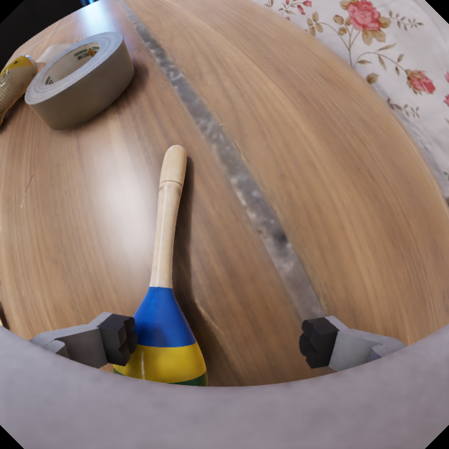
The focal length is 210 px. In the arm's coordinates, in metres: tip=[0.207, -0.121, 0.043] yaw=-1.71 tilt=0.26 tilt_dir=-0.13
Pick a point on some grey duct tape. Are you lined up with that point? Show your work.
Grey duct tape: at (58, 90)
Spot straight below the gripper: (218, 314)
Error right in the picture ≈ -0.155 m
Error up in the picture ≈ 0.174 m
Picture right, in the arm's axes = (cos(yaw), sin(yaw)) = (cos(-1.71), sin(-1.71)) = (-0.139, -0.990)
Picture up, in the arm's axes = (-sin(yaw), cos(yaw)) = (0.990, -0.139)
Move = error right × picture right + error up × picture up = -0.155 × (-0.139, -0.990) + 0.174 × (0.990, -0.139) = (0.194, 0.129) m
New position = tip + move = (0.207, -0.121) + (0.194, 0.129) = (0.401, 0.008) m
Length of the move = √(0.194² + 0.129²) = 0.233 m
Lined up (within 0.02 m)? 0.233 ≥ 0.02, so no
